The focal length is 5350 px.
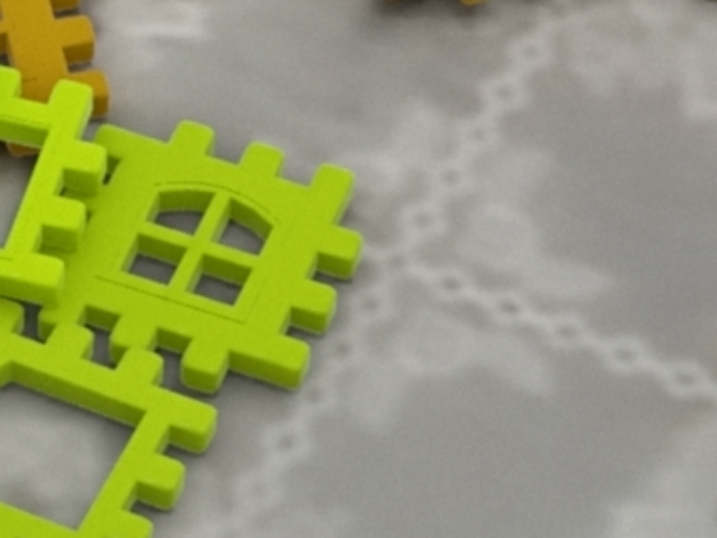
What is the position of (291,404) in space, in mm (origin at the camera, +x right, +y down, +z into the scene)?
(-12, 24, 962)

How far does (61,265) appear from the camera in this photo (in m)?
0.963

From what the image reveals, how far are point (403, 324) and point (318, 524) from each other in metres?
0.048

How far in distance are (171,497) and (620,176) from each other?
116 millimetres

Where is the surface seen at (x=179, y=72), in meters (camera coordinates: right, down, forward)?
(-0.034, -0.037, 1.011)

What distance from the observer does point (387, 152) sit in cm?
100.1

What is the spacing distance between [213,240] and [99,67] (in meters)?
0.051

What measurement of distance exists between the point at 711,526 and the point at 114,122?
141mm

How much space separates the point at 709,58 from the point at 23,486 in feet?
0.543

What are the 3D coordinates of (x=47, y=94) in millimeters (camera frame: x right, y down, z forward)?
(-58, -32, 997)

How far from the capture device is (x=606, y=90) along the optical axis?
3.326 feet

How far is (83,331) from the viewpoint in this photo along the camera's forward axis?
96.2 centimetres

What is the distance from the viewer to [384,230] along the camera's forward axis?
0.989 meters

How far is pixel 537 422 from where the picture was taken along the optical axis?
0.962 meters

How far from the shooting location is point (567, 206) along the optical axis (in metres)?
0.995

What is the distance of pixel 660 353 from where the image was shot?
0.974 meters

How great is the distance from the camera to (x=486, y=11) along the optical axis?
1.025 meters

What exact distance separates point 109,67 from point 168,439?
0.299ft
